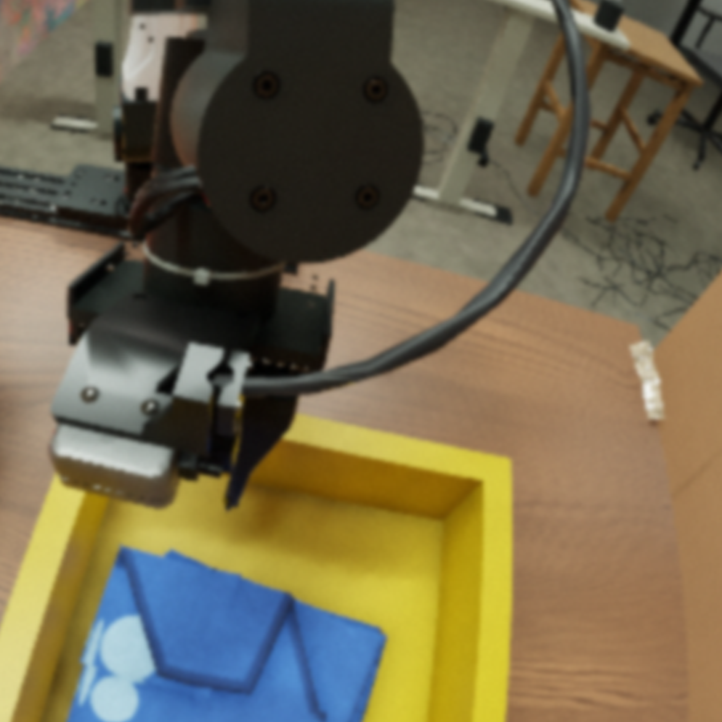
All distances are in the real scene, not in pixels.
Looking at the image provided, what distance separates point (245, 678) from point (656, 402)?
1.634 ft

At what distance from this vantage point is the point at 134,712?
319 millimetres

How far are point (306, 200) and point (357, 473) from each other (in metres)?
0.309

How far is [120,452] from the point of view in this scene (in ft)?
0.578

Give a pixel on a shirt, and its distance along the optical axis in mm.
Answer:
(224, 678), 333 mm

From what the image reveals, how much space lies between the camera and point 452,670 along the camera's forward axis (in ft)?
1.236

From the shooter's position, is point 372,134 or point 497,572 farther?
point 497,572

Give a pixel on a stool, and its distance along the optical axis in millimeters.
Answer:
(635, 49), 1670 millimeters

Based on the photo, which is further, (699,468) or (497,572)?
(699,468)

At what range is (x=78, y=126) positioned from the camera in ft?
5.758

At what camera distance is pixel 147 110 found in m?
0.433

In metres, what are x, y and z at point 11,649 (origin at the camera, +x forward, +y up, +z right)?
(0.276, -0.161, -0.184)

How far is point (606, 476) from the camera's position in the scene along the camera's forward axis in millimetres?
559

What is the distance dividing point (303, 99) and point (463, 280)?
54.5cm

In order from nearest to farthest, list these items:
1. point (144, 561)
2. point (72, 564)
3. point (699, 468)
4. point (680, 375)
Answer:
point (72, 564)
point (144, 561)
point (699, 468)
point (680, 375)

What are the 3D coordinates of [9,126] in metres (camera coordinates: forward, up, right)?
(1.727, 0.794, -1.145)

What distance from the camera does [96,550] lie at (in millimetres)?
394

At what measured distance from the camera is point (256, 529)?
17.26 inches

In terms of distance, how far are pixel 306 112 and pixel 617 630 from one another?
496 millimetres
